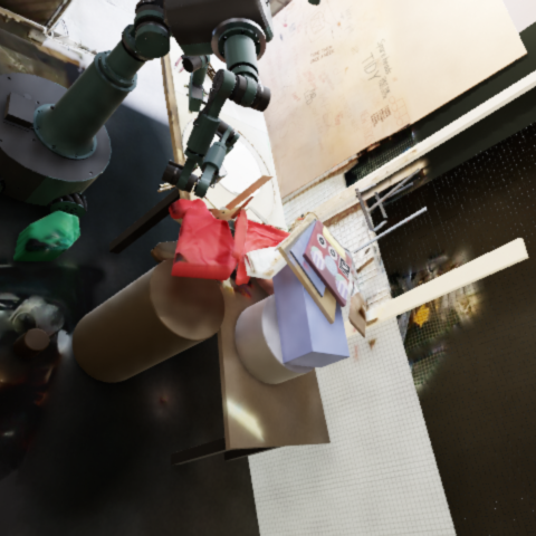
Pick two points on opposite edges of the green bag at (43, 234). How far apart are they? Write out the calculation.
Real size ≈ 15.8 cm
Edges: (36, 221), (56, 257)
Apparent size = √((56 - 36)² + (257 - 221)²) = 41 px
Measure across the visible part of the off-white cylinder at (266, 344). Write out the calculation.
Real size ≈ 31.7 cm
Edges: (247, 308), (286, 380)
Apparent size = √((286 - 247)² + (380 - 308)²) = 82 px
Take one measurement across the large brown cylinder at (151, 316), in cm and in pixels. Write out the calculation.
Real size ≈ 62.9 cm
Edges: (75, 355), (218, 283)
Apparent size = √((218 - 75)² + (355 - 283)²) = 160 px
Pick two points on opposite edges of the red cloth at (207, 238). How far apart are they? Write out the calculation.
Real size ≈ 19.6 cm
Edges: (177, 240), (233, 238)
Apparent size = √((233 - 177)² + (240 - 238)²) = 56 px
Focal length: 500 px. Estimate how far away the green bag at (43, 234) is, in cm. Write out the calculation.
Distance = focal length × real size / apparent size = 500 × 15.8 / 41 = 192.7 cm
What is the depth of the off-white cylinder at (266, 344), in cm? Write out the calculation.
Distance = focal length × real size / apparent size = 500 × 31.7 / 82 = 193.3 cm
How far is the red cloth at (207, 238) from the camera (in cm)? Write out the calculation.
Distance = focal length × real size / apparent size = 500 × 19.6 / 56 = 175.0 cm
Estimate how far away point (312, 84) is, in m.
2.399
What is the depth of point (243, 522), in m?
2.217
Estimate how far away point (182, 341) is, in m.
1.685
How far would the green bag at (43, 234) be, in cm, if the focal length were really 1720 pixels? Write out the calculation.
Distance = focal length × real size / apparent size = 1720 × 15.8 / 41 = 662.8 cm
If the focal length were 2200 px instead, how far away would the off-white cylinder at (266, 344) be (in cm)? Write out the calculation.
Distance = focal length × real size / apparent size = 2200 × 31.7 / 82 = 850.5 cm
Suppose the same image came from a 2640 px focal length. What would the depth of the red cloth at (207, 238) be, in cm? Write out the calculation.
Distance = focal length × real size / apparent size = 2640 × 19.6 / 56 = 924.0 cm
